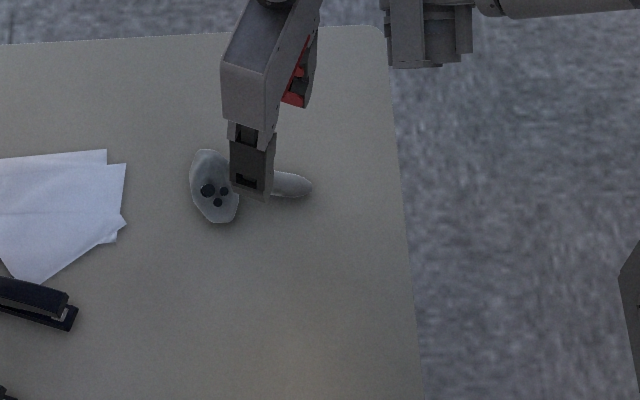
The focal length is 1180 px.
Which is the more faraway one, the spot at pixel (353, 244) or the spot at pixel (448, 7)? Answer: Farther: the spot at pixel (353, 244)
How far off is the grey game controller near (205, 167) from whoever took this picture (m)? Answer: 1.42 m, roughly.
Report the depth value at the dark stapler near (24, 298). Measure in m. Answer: Looks like 1.32 m.
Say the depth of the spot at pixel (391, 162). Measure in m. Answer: The depth is 1.47 m.
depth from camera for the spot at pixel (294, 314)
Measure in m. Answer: Approximately 1.38 m.
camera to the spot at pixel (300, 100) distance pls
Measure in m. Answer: 1.34 m from the camera.
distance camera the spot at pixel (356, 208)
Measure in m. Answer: Its depth is about 1.44 m.
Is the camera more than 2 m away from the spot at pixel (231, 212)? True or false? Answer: false
